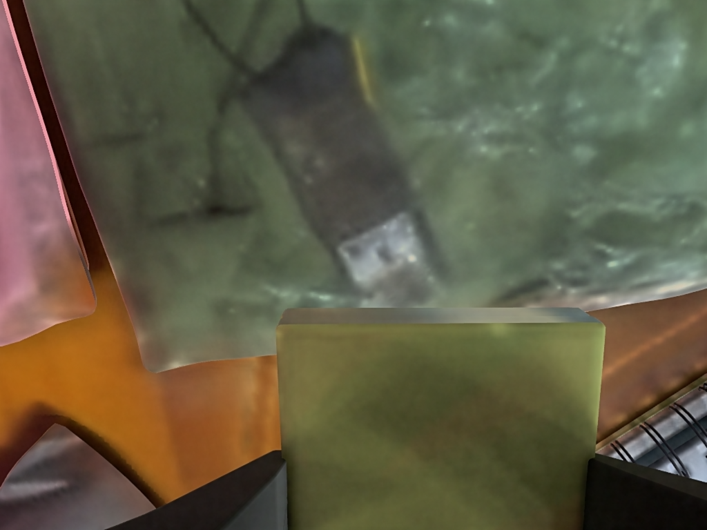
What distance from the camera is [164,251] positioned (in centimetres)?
17.6

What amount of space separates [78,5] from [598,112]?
15.8 cm

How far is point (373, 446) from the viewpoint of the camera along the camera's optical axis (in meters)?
0.065

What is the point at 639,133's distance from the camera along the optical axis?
0.166 m

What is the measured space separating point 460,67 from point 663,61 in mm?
60

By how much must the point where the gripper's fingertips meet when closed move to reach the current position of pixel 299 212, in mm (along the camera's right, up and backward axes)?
(-27, 48, -97)

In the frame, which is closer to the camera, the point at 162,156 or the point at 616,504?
the point at 616,504

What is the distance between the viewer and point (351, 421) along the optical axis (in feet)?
0.211

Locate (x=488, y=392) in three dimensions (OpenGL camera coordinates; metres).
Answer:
(0.016, -0.015, -0.064)

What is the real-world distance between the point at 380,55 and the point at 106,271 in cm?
12.4

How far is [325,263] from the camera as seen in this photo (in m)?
0.175

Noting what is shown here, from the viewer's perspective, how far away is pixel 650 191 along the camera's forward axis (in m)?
0.171

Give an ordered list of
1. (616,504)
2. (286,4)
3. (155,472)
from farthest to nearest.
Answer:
(155,472)
(286,4)
(616,504)

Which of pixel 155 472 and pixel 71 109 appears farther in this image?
pixel 155 472

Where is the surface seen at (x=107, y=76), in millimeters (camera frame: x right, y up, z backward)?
(-74, 57, -164)

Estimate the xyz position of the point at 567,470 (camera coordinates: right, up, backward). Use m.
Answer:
(0.026, -0.025, -0.066)

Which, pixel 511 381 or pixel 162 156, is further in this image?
pixel 162 156

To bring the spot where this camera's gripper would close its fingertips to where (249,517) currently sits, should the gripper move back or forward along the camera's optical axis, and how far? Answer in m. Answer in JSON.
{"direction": "back", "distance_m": 0.030}

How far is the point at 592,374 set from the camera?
0.208 feet

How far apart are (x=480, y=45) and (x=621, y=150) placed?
5.4 cm

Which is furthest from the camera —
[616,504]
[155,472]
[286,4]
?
[155,472]

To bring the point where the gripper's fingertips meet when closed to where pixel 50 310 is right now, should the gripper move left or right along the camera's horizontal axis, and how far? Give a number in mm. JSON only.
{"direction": "left", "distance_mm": 101}

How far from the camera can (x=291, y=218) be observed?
172mm

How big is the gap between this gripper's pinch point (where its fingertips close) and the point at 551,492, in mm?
17

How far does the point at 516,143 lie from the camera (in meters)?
0.166

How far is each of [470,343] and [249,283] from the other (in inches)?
4.88
